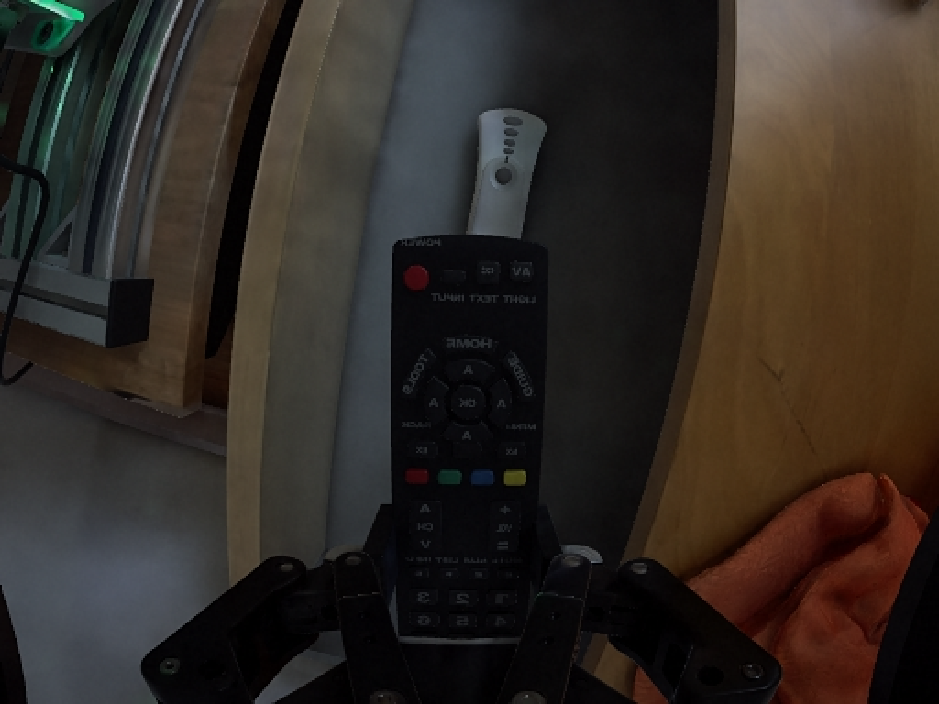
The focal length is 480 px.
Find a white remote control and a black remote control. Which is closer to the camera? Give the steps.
White remote control: at (501, 175), depth ~ 38.5 cm
Black remote control: at (452, 591), depth ~ 15.7 cm
Compare the depths: 15.7 < 38.5
Answer: black remote control
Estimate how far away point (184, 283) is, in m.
0.25
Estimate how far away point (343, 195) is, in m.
0.35
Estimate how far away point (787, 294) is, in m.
0.20
